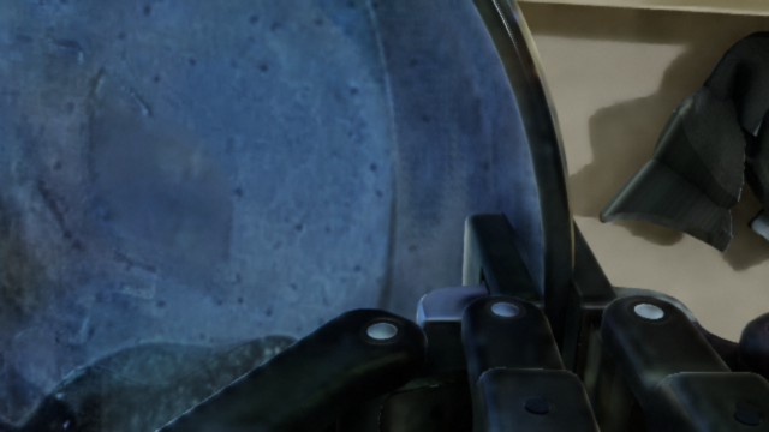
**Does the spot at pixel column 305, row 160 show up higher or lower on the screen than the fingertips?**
The spot at pixel column 305, row 160 is higher in the picture.

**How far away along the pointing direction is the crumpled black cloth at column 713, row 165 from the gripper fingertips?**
0.282 metres more.

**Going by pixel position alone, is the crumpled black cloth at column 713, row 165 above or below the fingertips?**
In the camera image, the crumpled black cloth at column 713, row 165 is above the fingertips.

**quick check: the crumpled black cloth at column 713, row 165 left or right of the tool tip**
For the crumpled black cloth at column 713, row 165, it's right.

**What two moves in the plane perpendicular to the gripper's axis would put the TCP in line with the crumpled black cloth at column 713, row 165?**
Move 0.154 metres right and 0.081 metres down.

